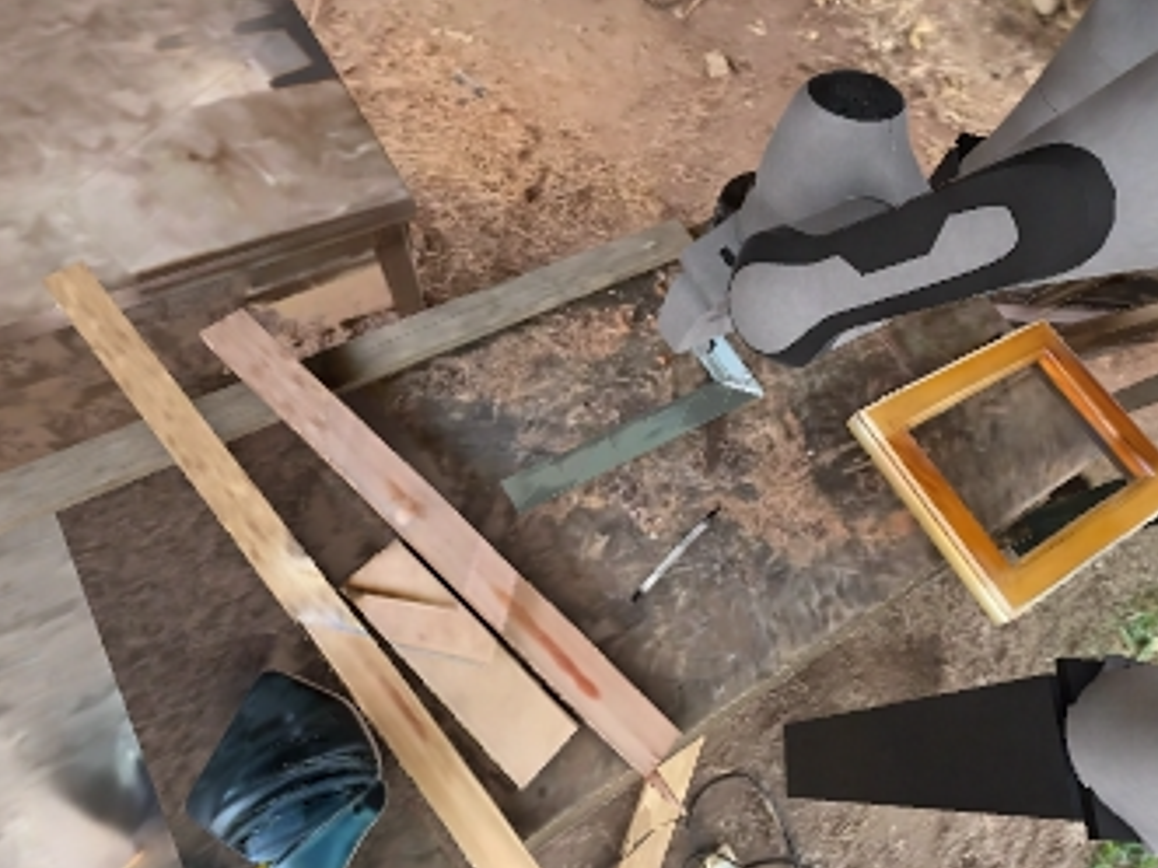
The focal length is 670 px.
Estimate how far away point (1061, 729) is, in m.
0.682
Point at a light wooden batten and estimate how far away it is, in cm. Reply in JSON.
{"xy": [334, 635], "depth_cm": 57.5}
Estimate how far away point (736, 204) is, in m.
0.856
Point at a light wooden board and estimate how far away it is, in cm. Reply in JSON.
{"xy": [393, 596], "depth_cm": 60.6}
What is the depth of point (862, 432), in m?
0.765
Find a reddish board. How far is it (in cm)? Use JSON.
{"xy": [323, 411], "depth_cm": 65.0}
